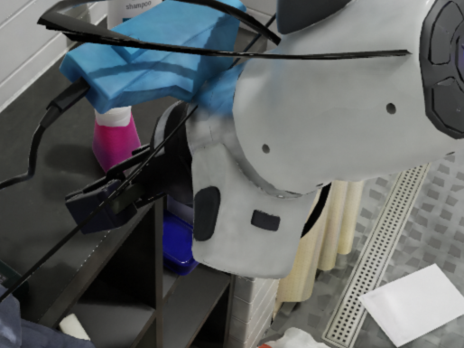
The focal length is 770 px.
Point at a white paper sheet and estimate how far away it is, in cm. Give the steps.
Pixel: (420, 299)
Edges: (402, 277), (429, 331)
Span in the image = sqrt((429 - 402)^2 + (331 - 277)^2) = 60 px
Actual span ≈ 14.3 cm
Depth = focal length * actual span / span in the image = 770 * 14.3 / 60 = 183.5 cm
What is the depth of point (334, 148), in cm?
38.3
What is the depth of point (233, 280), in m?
1.42
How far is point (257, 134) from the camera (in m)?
0.42
